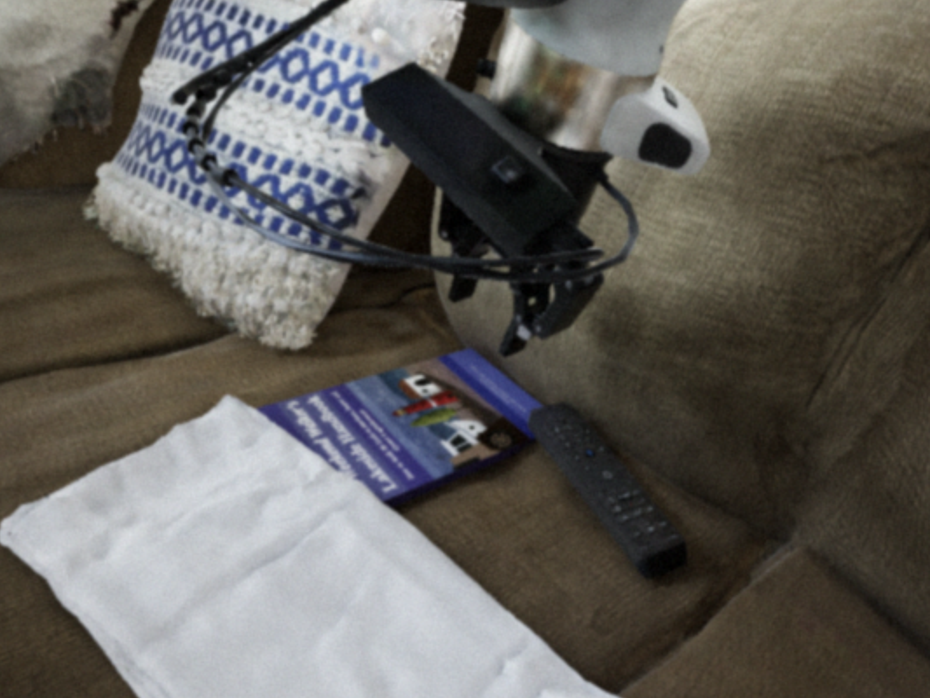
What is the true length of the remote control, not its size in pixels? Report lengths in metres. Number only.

0.181

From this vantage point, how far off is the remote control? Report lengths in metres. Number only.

0.514

